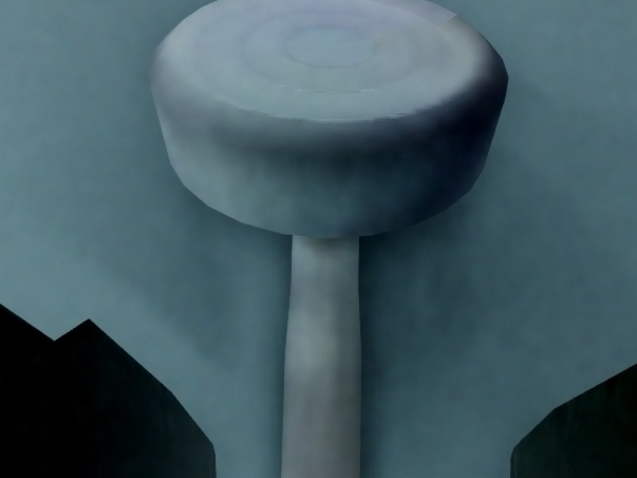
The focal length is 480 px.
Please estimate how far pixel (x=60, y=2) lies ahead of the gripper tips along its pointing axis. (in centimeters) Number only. 8.1
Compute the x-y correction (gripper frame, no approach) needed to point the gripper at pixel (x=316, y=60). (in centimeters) 0.8 left; 6.9 up
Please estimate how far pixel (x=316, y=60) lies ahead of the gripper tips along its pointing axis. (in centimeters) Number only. 2.5
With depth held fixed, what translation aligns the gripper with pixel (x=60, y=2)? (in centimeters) 9.2 left; 9.8 up
